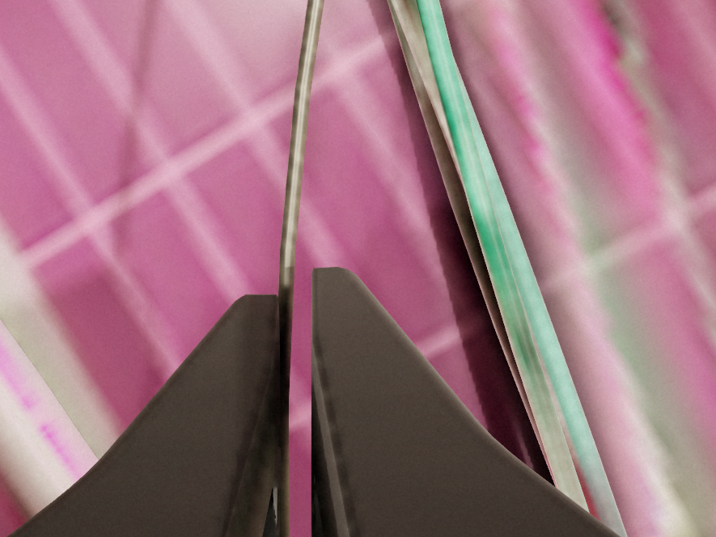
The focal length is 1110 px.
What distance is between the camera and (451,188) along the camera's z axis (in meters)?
0.113

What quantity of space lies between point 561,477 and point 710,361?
2.0 centimetres

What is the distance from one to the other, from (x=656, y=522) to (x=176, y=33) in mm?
74

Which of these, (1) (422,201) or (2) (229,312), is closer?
(2) (229,312)

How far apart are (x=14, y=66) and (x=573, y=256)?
2.48 inches

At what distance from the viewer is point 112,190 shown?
0.120m

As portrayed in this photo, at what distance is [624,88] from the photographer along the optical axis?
0.365 ft

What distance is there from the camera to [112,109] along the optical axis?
0.118m

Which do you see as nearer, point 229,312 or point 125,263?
point 229,312

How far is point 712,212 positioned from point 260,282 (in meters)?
0.048

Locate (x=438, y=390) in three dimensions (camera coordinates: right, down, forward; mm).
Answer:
(4, 6, 56)

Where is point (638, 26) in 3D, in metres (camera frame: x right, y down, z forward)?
(0.028, -0.024, 0.110)

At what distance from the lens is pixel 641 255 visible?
0.116 metres

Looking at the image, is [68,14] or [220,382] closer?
[220,382]

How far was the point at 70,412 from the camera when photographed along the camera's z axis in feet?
0.419

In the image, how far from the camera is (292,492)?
0.127m

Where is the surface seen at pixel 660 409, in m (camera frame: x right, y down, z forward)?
(0.032, 0.015, 0.119)

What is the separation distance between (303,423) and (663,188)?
4.6 cm

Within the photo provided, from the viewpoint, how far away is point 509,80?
0.368 feet

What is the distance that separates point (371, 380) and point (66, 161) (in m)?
0.073

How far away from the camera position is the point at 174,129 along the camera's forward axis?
11.8 cm
